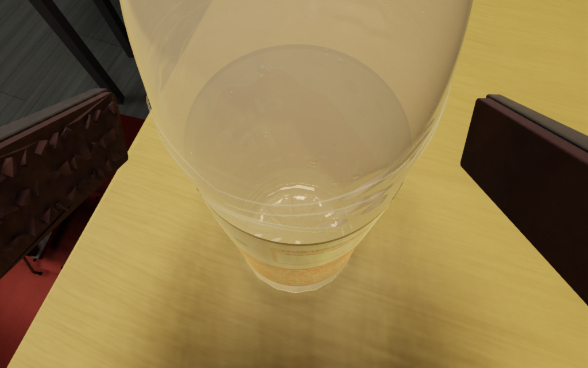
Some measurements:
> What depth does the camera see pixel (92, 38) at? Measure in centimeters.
about 125.2 cm
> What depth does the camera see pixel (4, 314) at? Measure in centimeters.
about 66.8 cm
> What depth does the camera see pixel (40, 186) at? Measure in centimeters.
about 6.7 cm
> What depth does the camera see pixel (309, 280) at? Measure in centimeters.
about 15.5 cm
